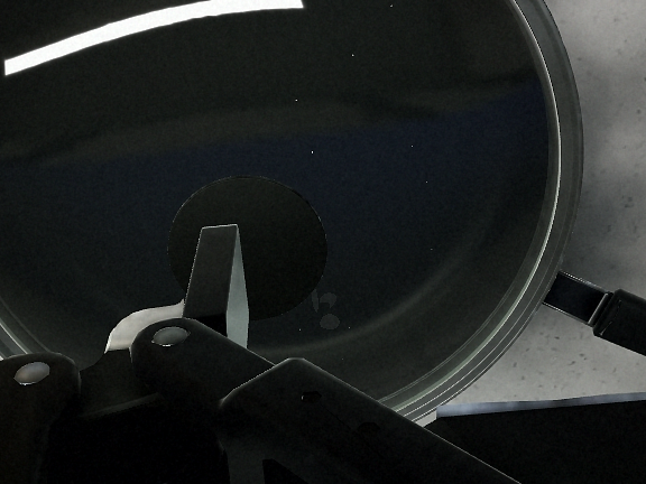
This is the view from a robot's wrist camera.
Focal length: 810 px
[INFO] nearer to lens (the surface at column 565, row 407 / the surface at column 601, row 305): The surface at column 565, row 407.
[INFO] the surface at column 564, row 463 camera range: 0.09 meters.
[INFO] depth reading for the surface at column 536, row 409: 0.10 meters.
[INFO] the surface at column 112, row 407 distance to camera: 0.11 meters.
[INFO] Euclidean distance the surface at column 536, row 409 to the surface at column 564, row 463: 0.01 meters.
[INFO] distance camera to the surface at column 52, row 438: 0.10 meters.
